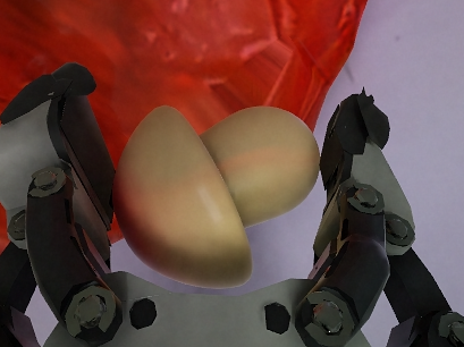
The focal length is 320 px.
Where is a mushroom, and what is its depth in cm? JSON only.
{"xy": [256, 158], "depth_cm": 10.3}
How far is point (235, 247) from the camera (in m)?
0.088
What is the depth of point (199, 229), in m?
0.086
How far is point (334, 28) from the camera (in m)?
0.190
